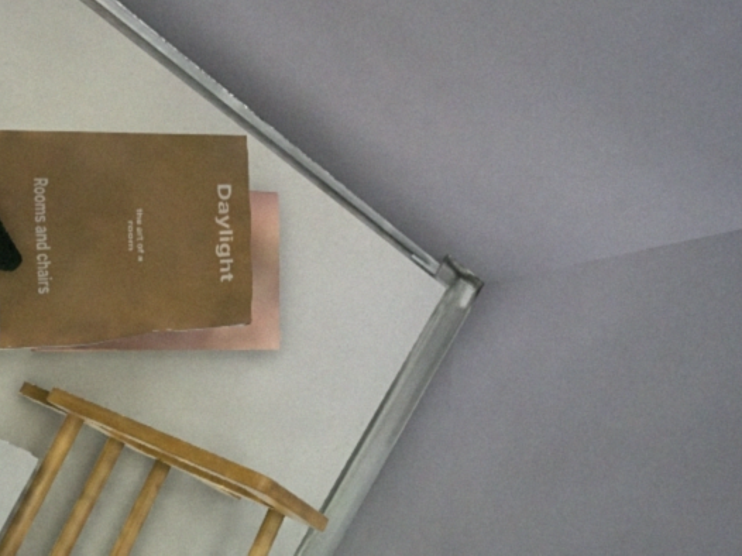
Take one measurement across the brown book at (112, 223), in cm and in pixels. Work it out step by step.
Actual size ~ 15.1 cm
Edges: (109, 132), (117, 338)
Size in pixels = sqrt((117 - 109)**2 + (338 - 132)**2) = 206 px
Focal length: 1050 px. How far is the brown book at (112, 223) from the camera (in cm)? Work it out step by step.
Distance = focal length * actual size / size in pixels = 1050 * 15.1 / 206 = 77.0 cm
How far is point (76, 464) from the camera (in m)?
0.912
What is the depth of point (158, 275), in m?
0.789
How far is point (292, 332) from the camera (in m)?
1.005
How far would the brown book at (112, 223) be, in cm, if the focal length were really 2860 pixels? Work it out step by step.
Distance = focal length * actual size / size in pixels = 2860 * 15.1 / 206 = 209.6 cm
